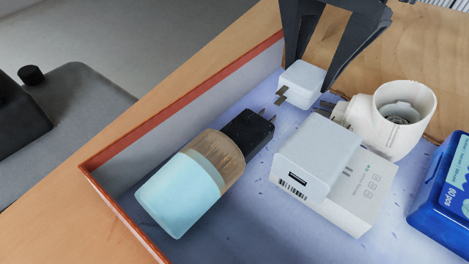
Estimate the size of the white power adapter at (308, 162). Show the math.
Real size ≈ 5.3 cm
Edges: (292, 186), (335, 122)
Size in pixels = √((335 - 292)² + (186 - 122)²) = 77 px
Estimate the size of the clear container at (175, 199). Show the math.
Real size ≈ 4.2 cm
Edges: (153, 218), (203, 169)
Size in pixels = √((203 - 153)² + (218 - 169)²) = 70 px
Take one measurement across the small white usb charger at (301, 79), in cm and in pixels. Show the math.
Real size ≈ 4.5 cm
Edges: (295, 106), (306, 62)
Size in pixels = √((306 - 295)² + (106 - 62)²) = 45 px
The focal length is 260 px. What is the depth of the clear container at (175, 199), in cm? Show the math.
Depth = focal length · real size / size in pixels = 260 · 4.2 / 70 = 15.6 cm
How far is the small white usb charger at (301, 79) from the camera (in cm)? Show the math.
Depth = focal length · real size / size in pixels = 260 · 4.5 / 45 = 26.0 cm
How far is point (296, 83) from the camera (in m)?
0.237
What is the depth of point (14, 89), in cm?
41.6
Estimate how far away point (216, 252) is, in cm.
17.0
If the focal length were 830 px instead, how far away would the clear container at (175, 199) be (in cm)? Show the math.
Depth = focal length · real size / size in pixels = 830 · 4.2 / 70 = 49.8 cm
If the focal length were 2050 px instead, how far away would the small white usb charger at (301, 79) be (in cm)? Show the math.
Depth = focal length · real size / size in pixels = 2050 · 4.5 / 45 = 205.0 cm
